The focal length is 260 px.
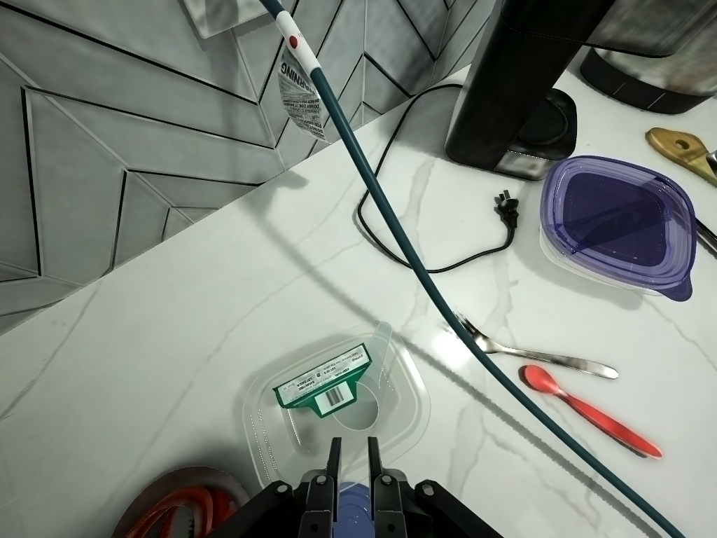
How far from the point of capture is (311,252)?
1.140 ft

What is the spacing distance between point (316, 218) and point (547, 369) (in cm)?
33.9

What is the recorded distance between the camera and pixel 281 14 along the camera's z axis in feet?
0.537

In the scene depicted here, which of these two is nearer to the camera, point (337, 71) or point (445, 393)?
point (445, 393)

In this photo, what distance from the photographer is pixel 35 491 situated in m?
0.258

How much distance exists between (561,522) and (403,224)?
1.162 ft

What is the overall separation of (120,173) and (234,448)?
0.988 feet

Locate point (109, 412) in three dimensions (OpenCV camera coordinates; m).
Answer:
(-0.269, 0.156, 0.281)

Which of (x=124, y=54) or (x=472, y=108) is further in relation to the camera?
(x=472, y=108)

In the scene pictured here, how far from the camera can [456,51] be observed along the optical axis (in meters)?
0.430

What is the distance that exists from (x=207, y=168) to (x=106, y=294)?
204mm

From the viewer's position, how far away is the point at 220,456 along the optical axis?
26.9cm

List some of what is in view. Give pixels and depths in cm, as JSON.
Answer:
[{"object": "teal cable", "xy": [279, 12], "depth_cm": 16.4}, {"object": "clear plastic container", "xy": [562, 259], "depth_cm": 30.6}, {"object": "purple lid", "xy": [609, 197], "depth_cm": 32.6}, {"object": "red spoon", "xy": [537, 376], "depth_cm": 29.4}]

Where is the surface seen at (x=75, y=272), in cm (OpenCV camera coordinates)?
(-33.4, 0.5, 30.6)

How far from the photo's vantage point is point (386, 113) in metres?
0.434

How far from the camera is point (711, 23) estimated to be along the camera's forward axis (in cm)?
33.5

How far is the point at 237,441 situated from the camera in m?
0.273

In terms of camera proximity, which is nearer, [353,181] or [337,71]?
[337,71]
